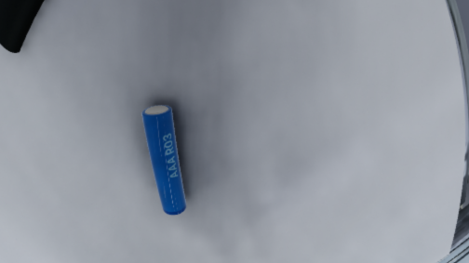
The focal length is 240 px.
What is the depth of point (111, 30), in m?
0.067
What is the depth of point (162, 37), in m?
0.070
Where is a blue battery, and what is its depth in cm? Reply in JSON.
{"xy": [158, 125], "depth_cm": 7.2}
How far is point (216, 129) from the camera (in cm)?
8.4
